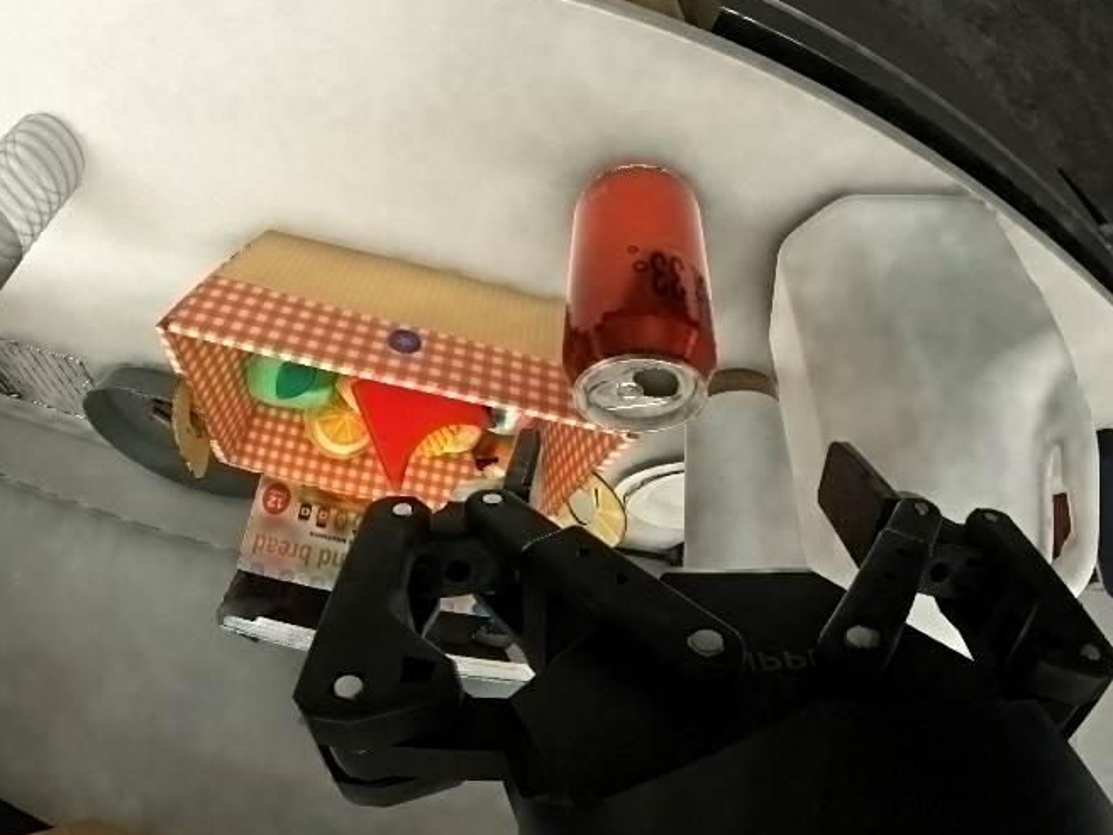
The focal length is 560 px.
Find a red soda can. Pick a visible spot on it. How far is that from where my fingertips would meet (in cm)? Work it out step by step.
Where the fingertips would meet: pixel (684, 445), depth ≈ 17.3 cm
Red soda can: pixel (639, 292), depth ≈ 21.0 cm
Ahead = object depth − fingertip depth = 21.0 − 17.3 = 3.7 cm
Right of the fingertips ≈ -1.0 cm
Down from the fingertips ≈ -5.6 cm
Straight-line distance = √(ahead² + right² + down²) = √(3.7² + (-1.0)² + (-5.6)²) = 6.8 cm
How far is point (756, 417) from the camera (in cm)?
37.6
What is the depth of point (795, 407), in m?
0.29
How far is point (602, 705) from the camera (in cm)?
7.1
